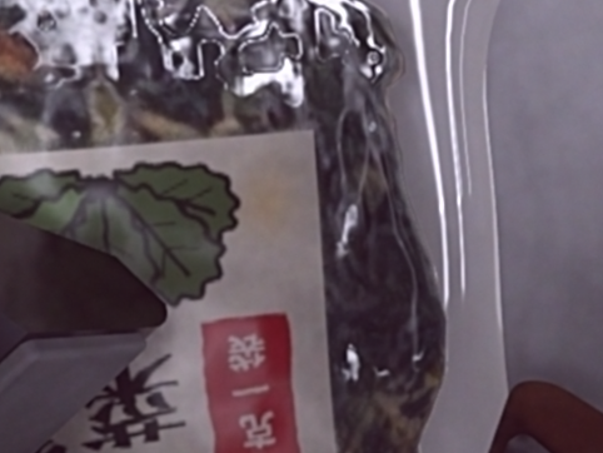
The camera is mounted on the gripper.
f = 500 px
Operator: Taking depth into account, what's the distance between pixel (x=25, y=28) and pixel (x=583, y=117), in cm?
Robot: 10.6 cm
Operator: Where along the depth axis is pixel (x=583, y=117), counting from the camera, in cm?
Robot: 9.9 cm
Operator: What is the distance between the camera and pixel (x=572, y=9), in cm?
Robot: 9.4 cm
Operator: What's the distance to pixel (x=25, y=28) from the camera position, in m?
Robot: 0.085 m
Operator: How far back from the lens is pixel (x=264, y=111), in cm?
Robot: 8.7 cm
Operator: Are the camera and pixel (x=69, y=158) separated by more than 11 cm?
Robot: No
